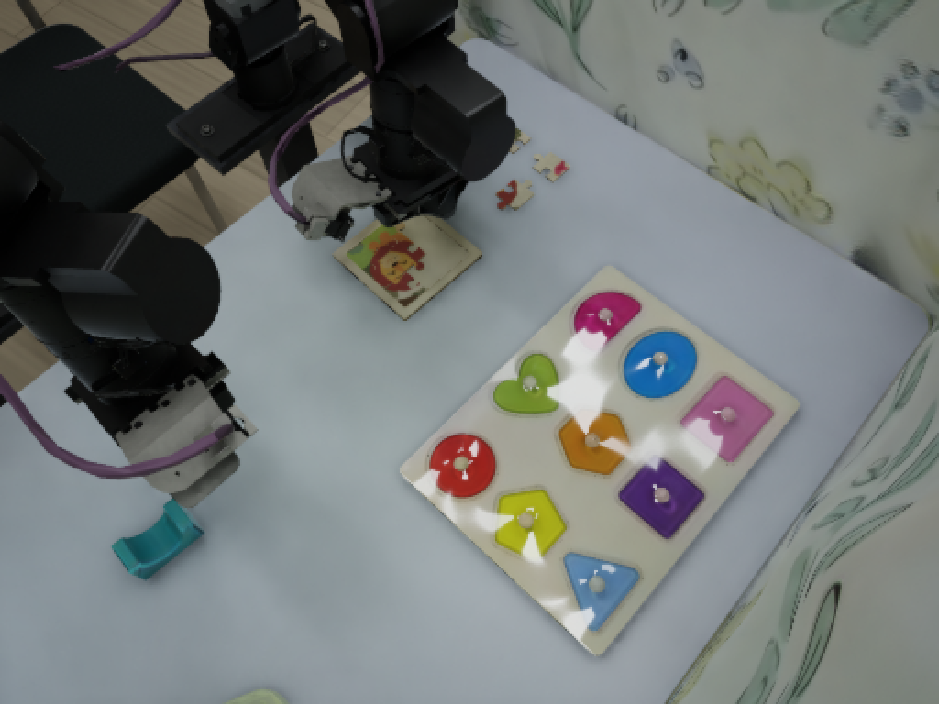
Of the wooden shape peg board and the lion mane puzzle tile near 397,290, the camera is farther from the lion mane puzzle tile.
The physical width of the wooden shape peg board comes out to 29.7 centimetres.
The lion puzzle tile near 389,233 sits 77.4 centimetres from the camera.
